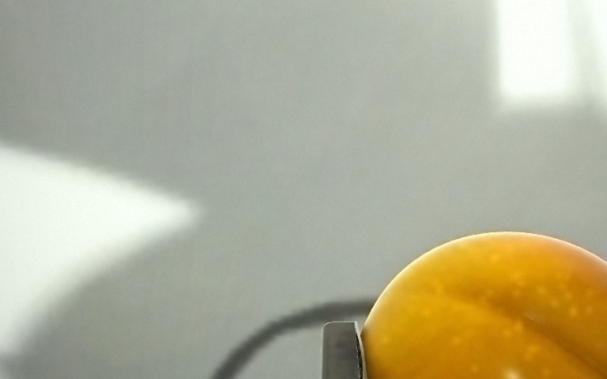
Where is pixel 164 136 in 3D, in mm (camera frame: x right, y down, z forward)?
(-41, -16, 239)

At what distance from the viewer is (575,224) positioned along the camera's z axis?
0.239 metres

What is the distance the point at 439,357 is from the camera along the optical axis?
5.19 inches

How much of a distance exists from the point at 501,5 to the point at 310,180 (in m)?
0.074

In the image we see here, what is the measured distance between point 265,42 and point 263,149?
1.23 inches

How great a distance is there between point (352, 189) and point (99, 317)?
3.53 inches

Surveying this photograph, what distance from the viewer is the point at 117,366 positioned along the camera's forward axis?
10.20 inches

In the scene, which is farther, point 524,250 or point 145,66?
point 145,66

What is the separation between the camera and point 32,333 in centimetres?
25.8

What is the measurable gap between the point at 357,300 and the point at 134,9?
109 millimetres

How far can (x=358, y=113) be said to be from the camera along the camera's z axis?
23.4cm

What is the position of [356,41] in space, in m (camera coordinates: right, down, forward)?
(0.015, -0.042, 0.229)

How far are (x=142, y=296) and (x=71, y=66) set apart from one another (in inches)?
2.87

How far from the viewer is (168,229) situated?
24.6cm

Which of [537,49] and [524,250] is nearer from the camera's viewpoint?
[524,250]

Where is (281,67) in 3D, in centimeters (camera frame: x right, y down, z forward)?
(-0.6, -3.5, 23.2)

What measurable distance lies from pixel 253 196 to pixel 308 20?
0.179ft

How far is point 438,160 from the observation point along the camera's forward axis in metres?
0.236

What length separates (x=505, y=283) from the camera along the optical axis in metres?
0.136

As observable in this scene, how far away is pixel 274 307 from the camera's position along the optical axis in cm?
25.1
